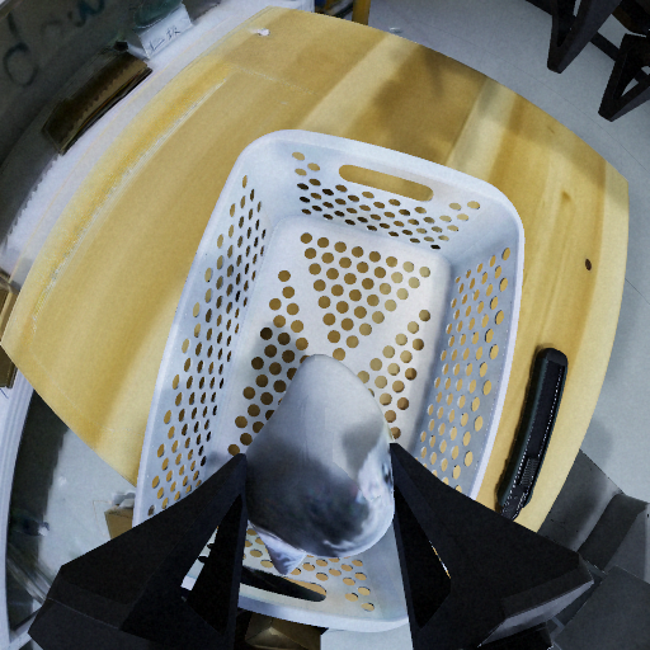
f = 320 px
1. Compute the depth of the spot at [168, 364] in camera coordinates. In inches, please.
Close to 5.9 inches.
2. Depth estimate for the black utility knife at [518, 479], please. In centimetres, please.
It's about 21.4 centimetres away.
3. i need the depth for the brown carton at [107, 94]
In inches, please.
Around 14.3 inches.
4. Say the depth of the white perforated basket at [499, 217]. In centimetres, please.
It's 17.6 centimetres away.
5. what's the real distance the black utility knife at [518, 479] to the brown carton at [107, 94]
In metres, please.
About 0.770 metres, straight-line.
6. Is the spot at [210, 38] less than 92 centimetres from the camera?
Yes.
